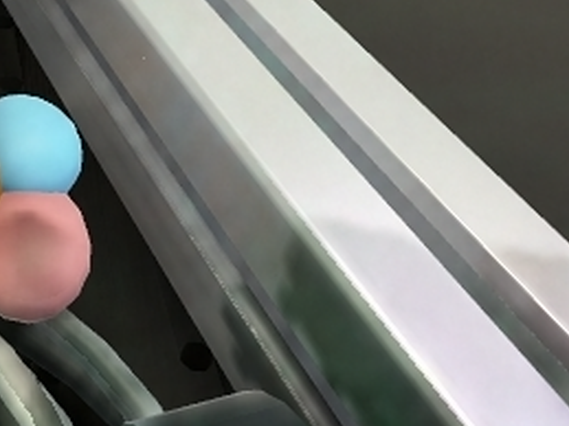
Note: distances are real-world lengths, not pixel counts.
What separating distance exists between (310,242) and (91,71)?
0.244 feet

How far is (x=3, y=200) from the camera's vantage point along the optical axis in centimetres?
10.5

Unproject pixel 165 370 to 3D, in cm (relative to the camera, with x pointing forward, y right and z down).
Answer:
(13.2, -2.0, 2.6)

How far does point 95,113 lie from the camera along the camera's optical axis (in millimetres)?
156

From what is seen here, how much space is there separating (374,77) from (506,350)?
0.183 ft

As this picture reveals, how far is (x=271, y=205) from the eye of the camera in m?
0.112

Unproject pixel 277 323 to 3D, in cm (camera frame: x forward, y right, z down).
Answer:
(13.2, -0.2, 1.8)

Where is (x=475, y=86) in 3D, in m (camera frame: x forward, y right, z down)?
(0.258, 0.059, -0.040)

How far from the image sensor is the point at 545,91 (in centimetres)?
26.8

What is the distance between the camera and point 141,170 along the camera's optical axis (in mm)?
144

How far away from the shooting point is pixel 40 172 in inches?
4.23

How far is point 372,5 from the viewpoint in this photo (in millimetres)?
279

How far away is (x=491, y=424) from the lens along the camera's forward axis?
0.094 metres

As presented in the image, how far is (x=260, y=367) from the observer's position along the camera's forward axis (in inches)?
4.87

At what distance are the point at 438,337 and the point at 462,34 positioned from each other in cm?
20.1

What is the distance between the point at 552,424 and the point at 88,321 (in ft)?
0.241
